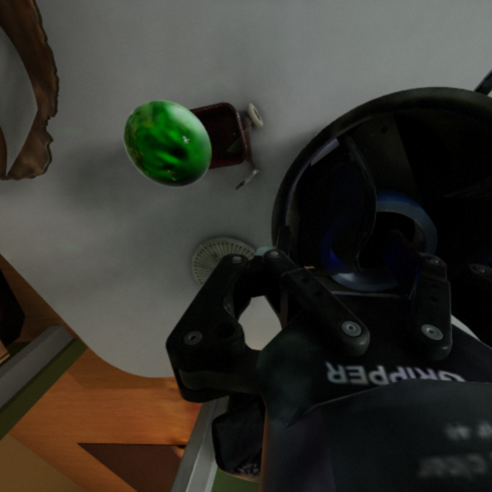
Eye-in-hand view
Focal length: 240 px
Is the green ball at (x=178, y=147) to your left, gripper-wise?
yes

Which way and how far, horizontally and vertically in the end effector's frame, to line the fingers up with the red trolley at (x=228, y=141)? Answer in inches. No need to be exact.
4 inches to the left, then 2 inches up

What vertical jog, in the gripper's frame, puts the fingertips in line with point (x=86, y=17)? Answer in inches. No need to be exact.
6 inches up

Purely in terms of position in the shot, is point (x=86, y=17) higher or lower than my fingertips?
higher

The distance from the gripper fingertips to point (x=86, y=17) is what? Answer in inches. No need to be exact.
around 11 inches

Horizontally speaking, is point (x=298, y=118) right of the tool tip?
no

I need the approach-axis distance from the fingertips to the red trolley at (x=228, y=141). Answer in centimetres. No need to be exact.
around 8 centimetres

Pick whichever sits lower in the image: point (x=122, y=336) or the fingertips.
point (x=122, y=336)

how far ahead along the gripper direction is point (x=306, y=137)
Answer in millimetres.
around 105 millimetres

